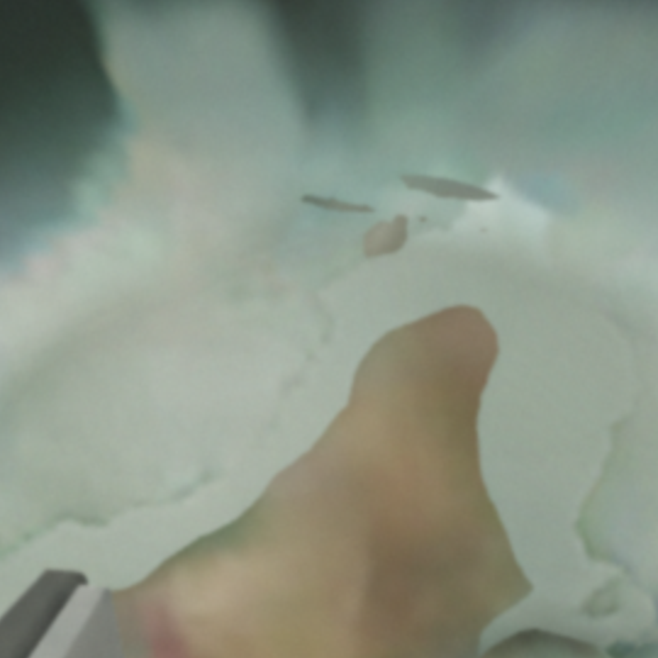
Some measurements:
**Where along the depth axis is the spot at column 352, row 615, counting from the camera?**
11.6 cm

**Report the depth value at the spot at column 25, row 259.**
11.9 cm

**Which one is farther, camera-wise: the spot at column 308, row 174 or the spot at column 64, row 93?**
the spot at column 308, row 174

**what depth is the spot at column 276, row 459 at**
12.4 cm

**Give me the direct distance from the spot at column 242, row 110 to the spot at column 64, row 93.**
2.8 cm

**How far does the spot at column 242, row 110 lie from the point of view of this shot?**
10.7 cm

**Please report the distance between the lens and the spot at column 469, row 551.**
11.8 cm

